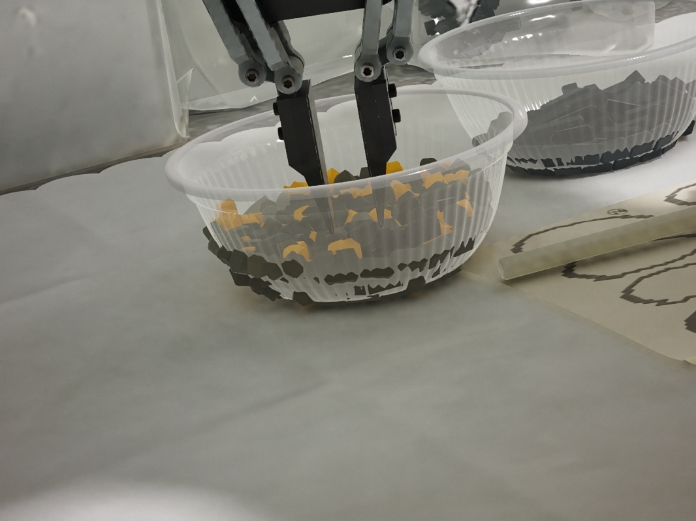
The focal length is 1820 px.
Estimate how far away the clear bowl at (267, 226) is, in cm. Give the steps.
Actual size ≈ 11.8 cm
Opposite edges: (205, 223), (504, 173)
Size in pixels = √((504 − 205)² + (223 − 173)²) = 303 px
Distance = focal length × actual size ÷ size in pixels = 1820 × 11.8 ÷ 303 = 70.9 cm
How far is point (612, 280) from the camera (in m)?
0.68
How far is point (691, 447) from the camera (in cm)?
54.4
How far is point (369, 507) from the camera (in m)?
0.54
